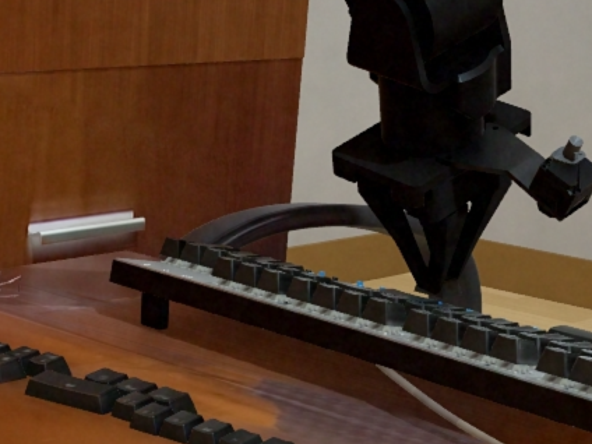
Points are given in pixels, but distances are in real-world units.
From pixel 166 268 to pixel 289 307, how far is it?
0.122 m

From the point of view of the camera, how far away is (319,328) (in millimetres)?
899

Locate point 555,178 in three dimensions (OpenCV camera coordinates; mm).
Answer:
(133, -23, 873)

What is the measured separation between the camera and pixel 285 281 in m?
0.935

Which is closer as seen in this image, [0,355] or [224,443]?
[224,443]

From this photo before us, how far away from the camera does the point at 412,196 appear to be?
2.949 ft

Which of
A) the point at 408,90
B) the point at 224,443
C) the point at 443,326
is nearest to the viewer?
the point at 224,443

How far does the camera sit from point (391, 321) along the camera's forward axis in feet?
2.872

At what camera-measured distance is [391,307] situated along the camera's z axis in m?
0.876

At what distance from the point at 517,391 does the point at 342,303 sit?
12.8 cm

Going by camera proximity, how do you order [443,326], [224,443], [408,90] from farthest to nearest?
[408,90] > [443,326] > [224,443]

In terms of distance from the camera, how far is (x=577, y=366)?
78.6 cm

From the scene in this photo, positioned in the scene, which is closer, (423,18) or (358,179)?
(423,18)

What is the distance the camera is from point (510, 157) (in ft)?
2.975

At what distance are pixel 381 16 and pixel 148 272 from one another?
8.96 inches

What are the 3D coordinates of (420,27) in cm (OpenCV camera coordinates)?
(6.4, -10.0, 87.1)

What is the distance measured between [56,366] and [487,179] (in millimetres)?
258

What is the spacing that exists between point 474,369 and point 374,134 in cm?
17.8

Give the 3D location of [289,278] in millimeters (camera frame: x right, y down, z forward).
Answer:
(-3, 31, 938)

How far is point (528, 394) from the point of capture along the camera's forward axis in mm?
798

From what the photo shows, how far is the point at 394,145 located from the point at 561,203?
10.2cm

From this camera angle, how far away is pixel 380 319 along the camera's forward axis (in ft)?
2.873
